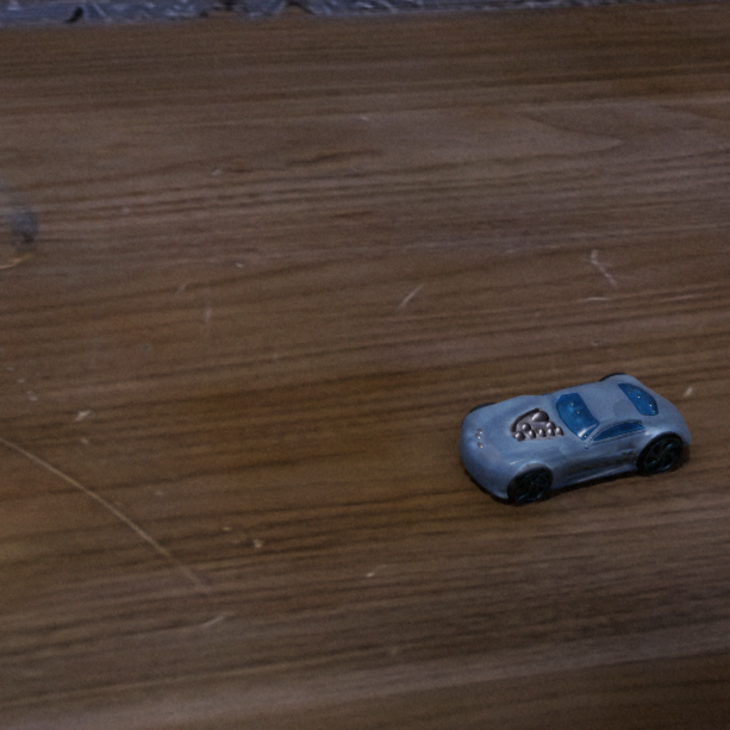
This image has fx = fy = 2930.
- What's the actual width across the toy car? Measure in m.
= 0.030
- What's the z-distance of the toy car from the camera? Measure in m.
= 0.884
